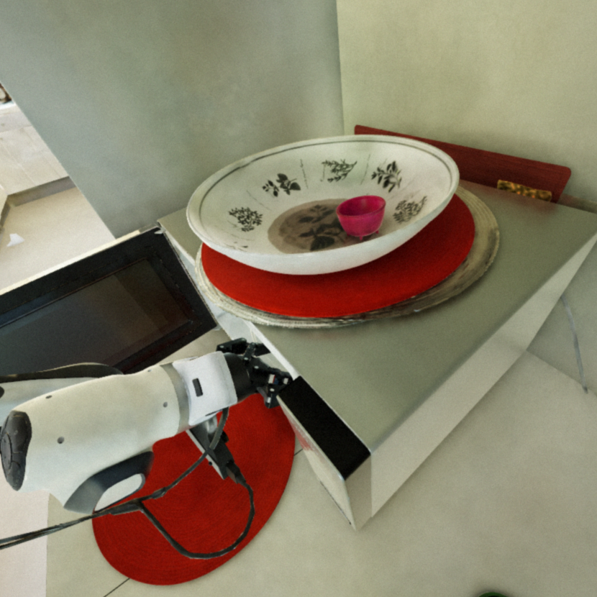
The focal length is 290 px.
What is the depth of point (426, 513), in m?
0.43
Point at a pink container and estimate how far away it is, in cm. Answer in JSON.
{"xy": [356, 211], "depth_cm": 38.1}
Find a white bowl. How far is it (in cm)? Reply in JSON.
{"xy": [257, 225], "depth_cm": 41.9}
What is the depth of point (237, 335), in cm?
65.7
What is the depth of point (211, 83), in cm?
51.9
